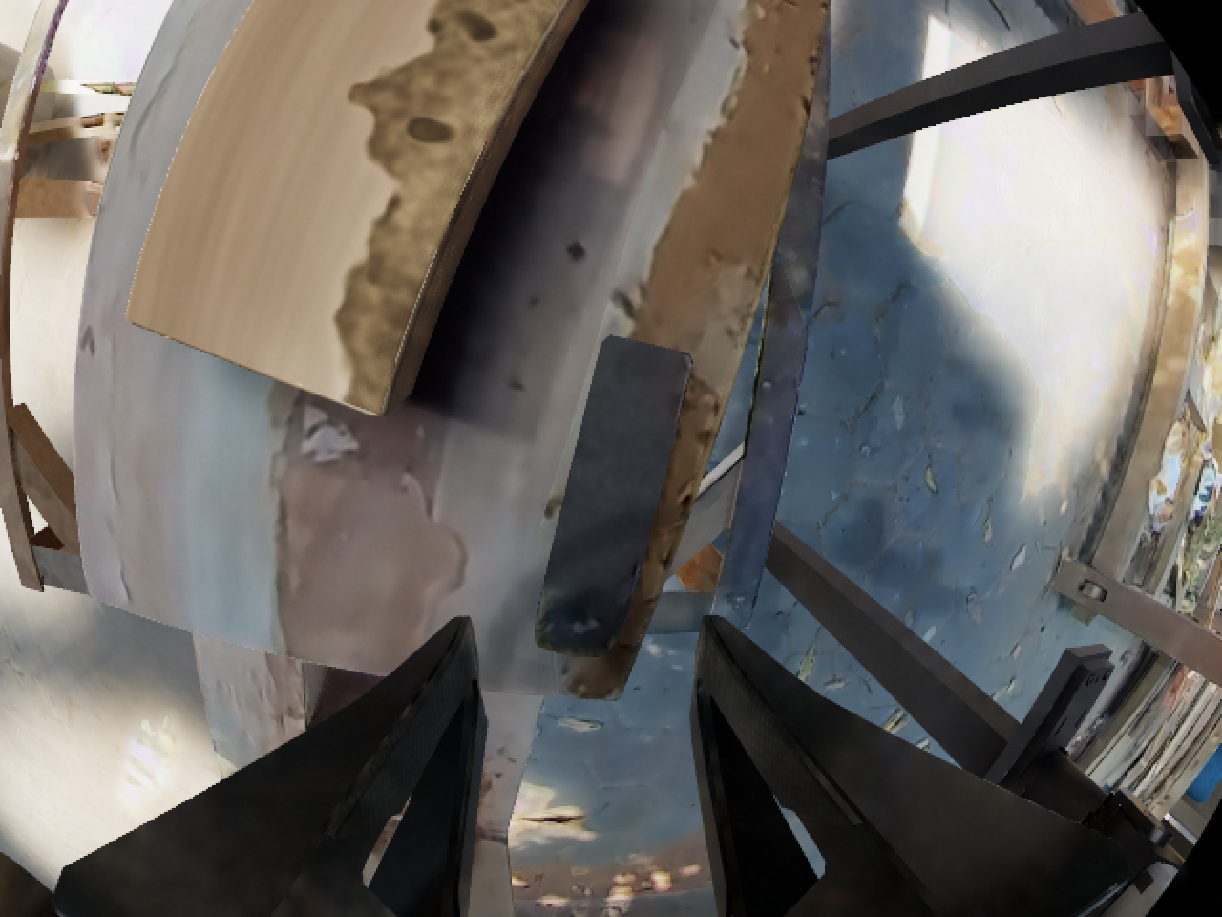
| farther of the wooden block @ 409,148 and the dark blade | the dark blade |
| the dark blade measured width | 2.4 centimetres |
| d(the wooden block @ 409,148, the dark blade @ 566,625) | 11.6 centimetres |
